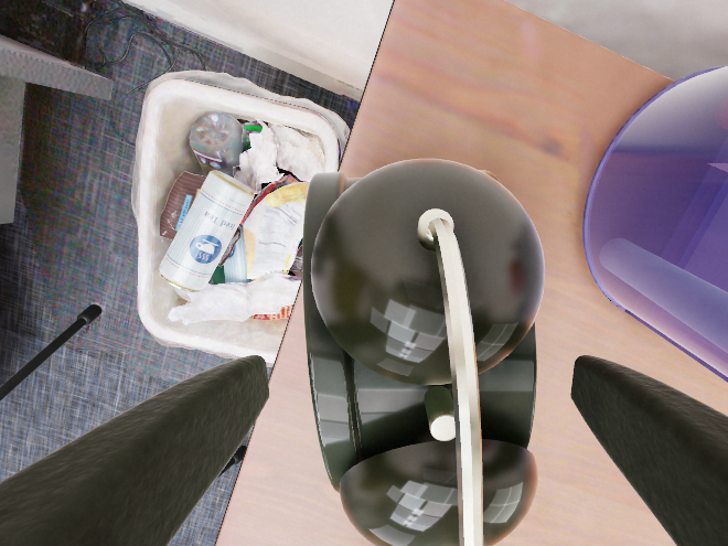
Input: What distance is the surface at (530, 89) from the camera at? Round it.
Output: 17 centimetres
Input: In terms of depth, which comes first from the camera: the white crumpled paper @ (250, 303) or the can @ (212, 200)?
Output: the can
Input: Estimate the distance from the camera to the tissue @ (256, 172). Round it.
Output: 58 centimetres
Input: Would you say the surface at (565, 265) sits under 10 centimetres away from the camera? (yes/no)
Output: no
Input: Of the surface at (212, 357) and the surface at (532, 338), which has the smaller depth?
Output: the surface at (532, 338)
